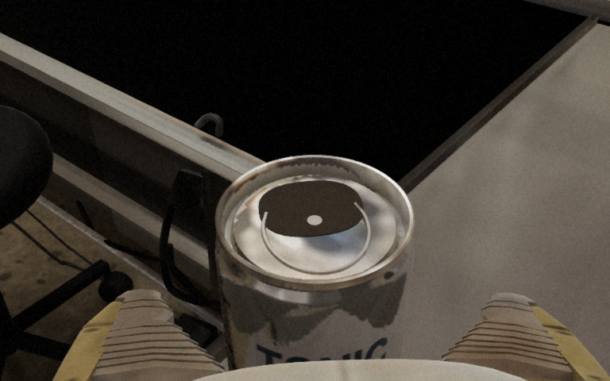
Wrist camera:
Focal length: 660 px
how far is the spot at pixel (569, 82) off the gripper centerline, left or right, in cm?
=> Probably 19.3 centimeters right.
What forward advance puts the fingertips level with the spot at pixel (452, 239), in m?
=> 0.148 meters from the fingertips.
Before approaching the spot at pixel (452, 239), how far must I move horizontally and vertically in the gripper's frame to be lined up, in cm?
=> It's 7.5 centimeters right and 1.8 centimeters down.
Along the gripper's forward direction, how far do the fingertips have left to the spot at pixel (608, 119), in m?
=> The spot at pixel (608, 119): 0.258 meters.
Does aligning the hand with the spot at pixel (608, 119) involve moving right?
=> Yep.
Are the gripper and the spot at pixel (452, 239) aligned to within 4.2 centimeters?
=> Nope.
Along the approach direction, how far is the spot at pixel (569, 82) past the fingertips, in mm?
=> Approximately 305 millimeters.
